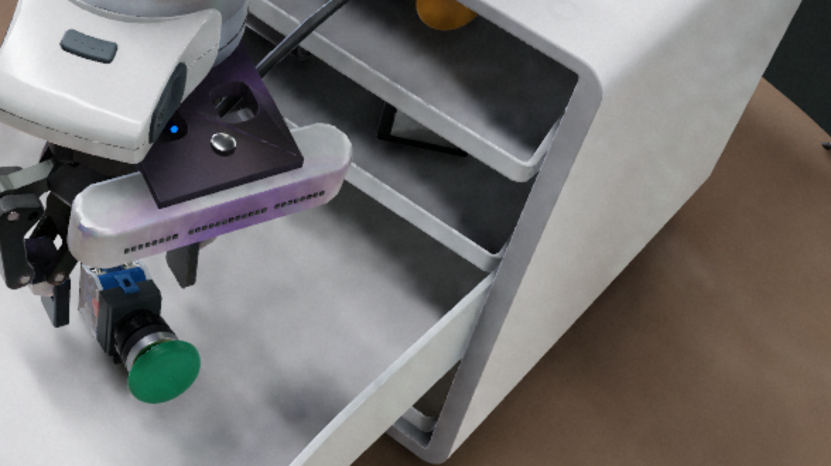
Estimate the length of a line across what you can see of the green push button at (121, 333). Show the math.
Physical size ≈ 3.6 cm
Edge pixels: (100, 347), (160, 310)
Apparent size = √((160 - 100)² + (347 - 310)²) = 70 px
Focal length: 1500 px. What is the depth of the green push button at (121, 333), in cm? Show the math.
Distance from the camera = focal length · physical size / apparent size = 1500 · 3.6 / 70 = 77.1 cm
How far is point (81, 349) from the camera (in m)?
0.766
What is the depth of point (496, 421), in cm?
90.2
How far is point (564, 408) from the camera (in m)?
0.920
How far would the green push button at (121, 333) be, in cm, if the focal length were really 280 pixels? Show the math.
Distance from the camera = focal length · physical size / apparent size = 280 · 3.6 / 70 = 14.4 cm
